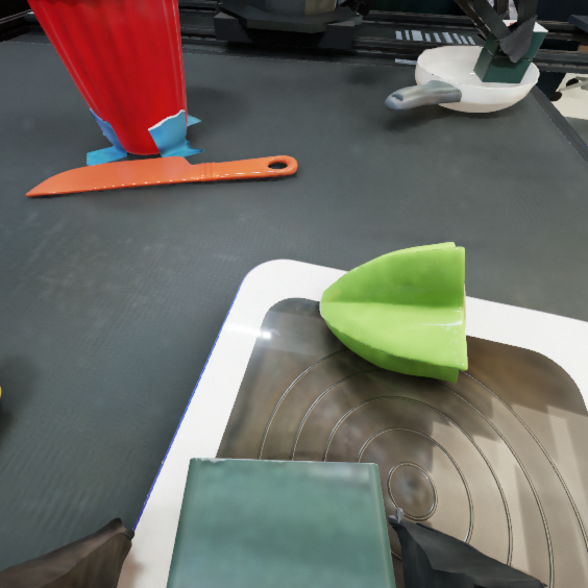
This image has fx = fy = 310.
**Question:** How far are the gripper fingertips from the orange knife seen at (170, 169), in millimetres?
**Answer:** 235

**Question:** Next target the point at (78, 58): what gripper-frame move gets the fingertips there, in millimetres? Use signs: + is right and down and forward.
**Answer:** -125, -197, 127

**Question:** What distance separates the point at (274, 218) from the camera, in millimetres?
**Answer:** 214

**Question:** What is the distance between the camera and the point at (139, 475), in millimetres?
**Answer:** 118

